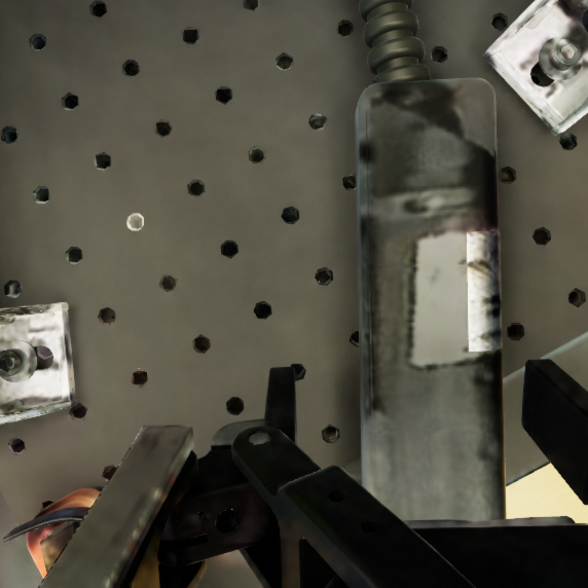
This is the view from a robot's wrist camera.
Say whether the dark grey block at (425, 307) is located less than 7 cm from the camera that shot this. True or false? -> false
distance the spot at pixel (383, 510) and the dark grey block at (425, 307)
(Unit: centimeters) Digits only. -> 9.2
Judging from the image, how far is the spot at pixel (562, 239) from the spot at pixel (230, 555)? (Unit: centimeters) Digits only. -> 17.1
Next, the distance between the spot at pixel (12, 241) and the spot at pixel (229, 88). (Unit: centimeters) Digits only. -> 9.7
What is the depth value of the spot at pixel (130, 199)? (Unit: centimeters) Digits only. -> 20.1
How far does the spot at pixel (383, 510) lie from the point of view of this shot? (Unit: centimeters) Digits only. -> 8.8
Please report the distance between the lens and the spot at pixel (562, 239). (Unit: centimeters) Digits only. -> 19.8
